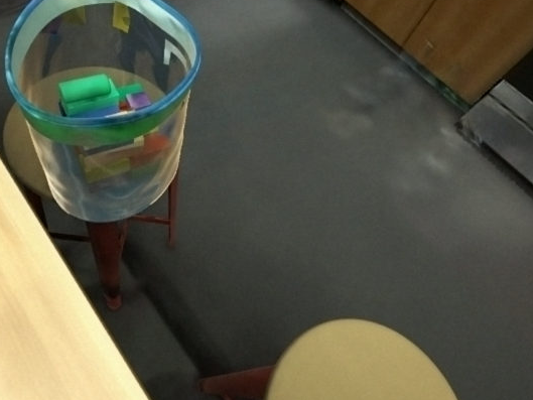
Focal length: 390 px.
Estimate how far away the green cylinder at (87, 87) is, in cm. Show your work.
True size ≈ 7.4 cm
Edge pixels: (60, 94), (109, 83)
Apparent size = √((109 − 60)² + (94 − 83)²) = 50 px
Distance = focal length × true size ÷ apparent size = 390 × 7.4 ÷ 50 = 57.7 cm
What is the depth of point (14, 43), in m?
0.508
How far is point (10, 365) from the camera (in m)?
0.285
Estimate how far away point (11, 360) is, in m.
0.287
